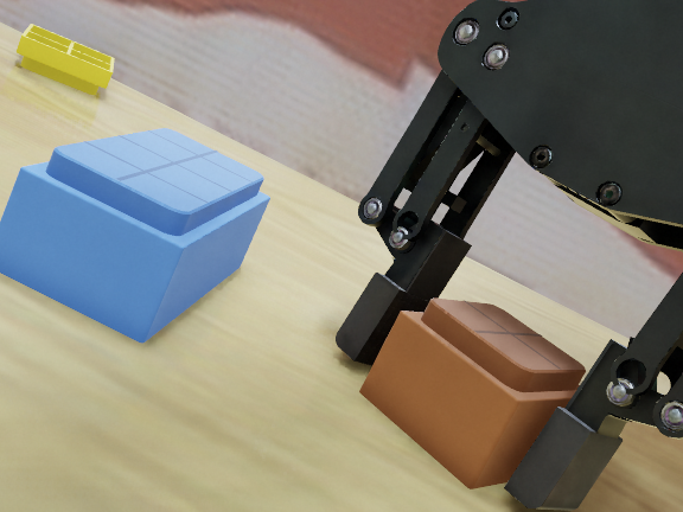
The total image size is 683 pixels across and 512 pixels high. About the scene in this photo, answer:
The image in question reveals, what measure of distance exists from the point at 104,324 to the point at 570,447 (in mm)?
85

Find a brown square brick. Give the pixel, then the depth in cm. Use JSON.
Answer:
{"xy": [444, 360], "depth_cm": 16.7}

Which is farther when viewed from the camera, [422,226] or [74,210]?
[422,226]

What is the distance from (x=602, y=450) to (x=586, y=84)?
6.9 centimetres

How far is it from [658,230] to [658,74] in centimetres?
3.1

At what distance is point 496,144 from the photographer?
19.9 cm

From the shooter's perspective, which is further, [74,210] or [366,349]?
[366,349]

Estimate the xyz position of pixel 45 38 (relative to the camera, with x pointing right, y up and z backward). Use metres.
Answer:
(-0.105, 0.078, -0.323)

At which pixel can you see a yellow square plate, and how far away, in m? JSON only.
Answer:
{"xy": [81, 65], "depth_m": 0.314}

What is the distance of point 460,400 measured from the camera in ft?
0.54

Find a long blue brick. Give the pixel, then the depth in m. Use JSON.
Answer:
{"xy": [117, 228], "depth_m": 0.154}

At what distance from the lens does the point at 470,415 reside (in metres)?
0.16

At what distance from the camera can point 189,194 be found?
167 mm

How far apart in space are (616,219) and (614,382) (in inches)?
1.30

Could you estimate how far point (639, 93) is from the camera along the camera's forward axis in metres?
0.16

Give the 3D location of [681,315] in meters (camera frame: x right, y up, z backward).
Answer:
(0.058, -0.010, -0.151)

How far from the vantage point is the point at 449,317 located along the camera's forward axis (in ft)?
0.56

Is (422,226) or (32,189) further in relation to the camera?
(422,226)

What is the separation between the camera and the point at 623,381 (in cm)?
15.4

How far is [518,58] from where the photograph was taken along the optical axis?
0.18 m
